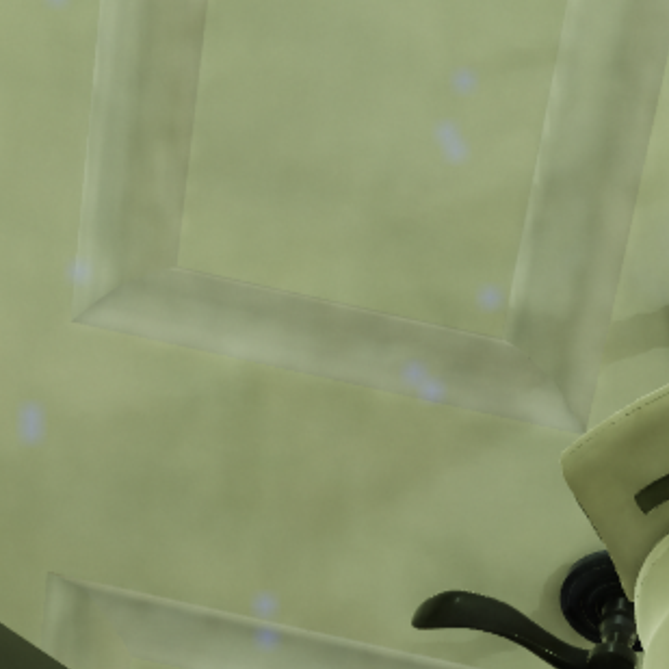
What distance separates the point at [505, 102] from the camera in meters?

The depth is 1.64 metres.

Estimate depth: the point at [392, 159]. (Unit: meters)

Somewhere near 1.68 metres.

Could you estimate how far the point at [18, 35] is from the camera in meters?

That's 1.67 metres.

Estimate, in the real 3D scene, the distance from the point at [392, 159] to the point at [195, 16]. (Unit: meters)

Roughly 0.11 metres in a straight line.

